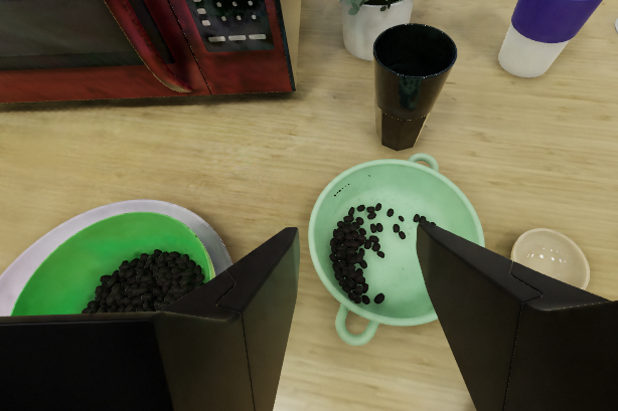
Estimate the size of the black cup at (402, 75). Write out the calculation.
True size ≈ 13.0 cm
Opposite edges: (376, 132), (427, 25)
Apparent size = √((427 - 376)² + (132 - 25)²) = 119 px
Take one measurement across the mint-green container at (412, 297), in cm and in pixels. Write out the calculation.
True size ≈ 15.5 cm
Opposite edges: (368, 160), (424, 323)
Apparent size = √((424 - 368)² + (323 - 160)²) = 172 px
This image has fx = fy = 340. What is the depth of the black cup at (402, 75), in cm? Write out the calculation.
Depth = focal length × true size / apparent size = 340 × 13.0 / 119 = 37.1 cm
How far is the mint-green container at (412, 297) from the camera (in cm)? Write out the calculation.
Depth = focal length × true size / apparent size = 340 × 15.5 / 172 = 30.6 cm
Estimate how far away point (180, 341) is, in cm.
3.9
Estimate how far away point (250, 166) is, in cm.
41.1
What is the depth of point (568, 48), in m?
0.49
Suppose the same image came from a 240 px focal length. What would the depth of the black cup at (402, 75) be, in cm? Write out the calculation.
Depth = focal length × true size / apparent size = 240 × 13.0 / 119 = 26.2 cm
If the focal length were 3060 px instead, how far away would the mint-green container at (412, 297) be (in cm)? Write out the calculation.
Depth = focal length × true size / apparent size = 3060 × 15.5 / 172 = 275.8 cm
